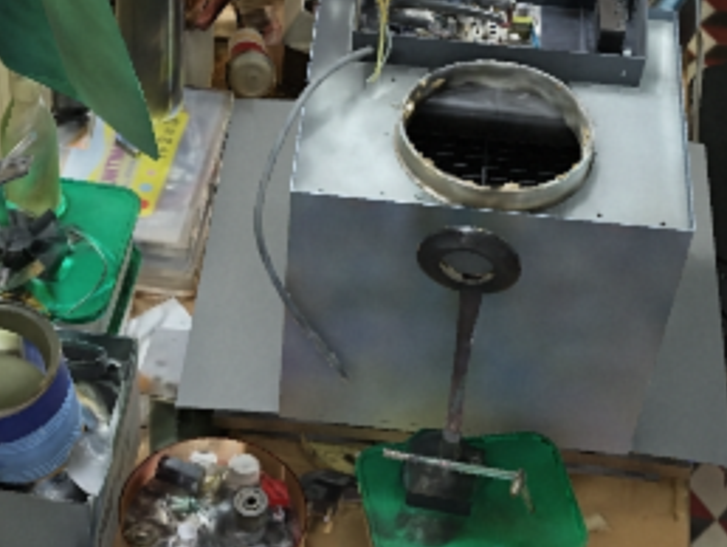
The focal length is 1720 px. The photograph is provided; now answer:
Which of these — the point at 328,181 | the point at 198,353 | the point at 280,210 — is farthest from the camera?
the point at 280,210

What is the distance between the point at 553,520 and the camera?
1479mm

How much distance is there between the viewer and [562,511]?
148.6 cm

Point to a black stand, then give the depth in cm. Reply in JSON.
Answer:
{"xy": [463, 255], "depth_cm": 134.3}

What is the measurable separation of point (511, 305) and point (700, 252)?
0.385 meters

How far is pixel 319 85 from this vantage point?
1.475 m

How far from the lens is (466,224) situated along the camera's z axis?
54.32 inches

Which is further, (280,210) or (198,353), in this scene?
(280,210)

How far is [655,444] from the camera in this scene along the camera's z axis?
5.196 ft

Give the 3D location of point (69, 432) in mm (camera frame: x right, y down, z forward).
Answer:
(-240, 130, 1393)

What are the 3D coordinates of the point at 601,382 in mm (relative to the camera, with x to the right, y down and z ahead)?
(205, 94, 1508)

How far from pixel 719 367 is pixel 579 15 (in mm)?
368

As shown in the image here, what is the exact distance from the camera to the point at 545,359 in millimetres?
1492

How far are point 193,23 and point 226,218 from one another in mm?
242

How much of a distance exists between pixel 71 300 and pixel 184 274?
216mm

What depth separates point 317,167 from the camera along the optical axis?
1406 millimetres

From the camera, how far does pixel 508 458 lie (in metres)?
1.525
